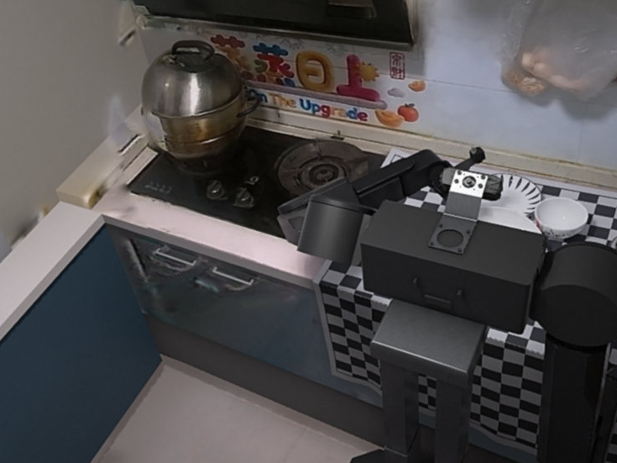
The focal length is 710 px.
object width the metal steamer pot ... 32 centimetres
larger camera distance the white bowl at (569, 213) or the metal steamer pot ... the metal steamer pot
